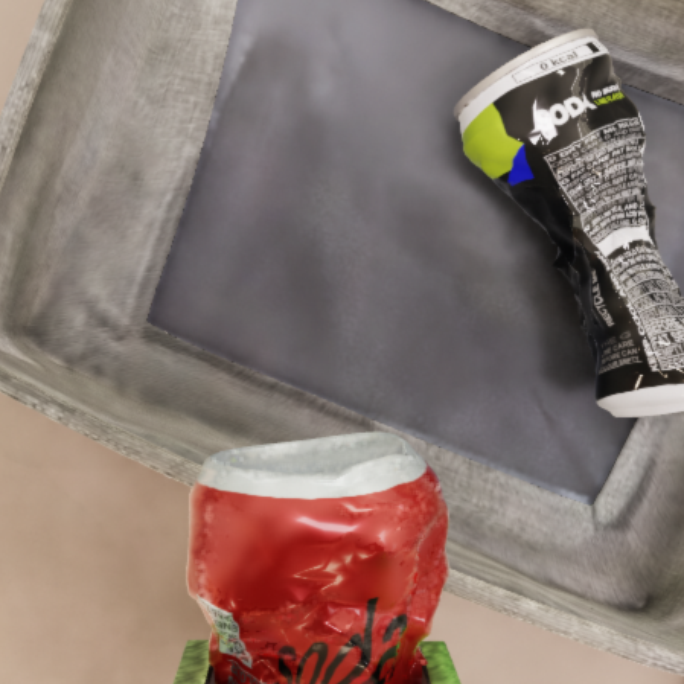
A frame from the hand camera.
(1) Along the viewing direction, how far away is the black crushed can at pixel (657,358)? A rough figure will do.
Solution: 28 cm.
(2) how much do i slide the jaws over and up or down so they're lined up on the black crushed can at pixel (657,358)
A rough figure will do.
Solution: 11 cm right, then 7 cm up.
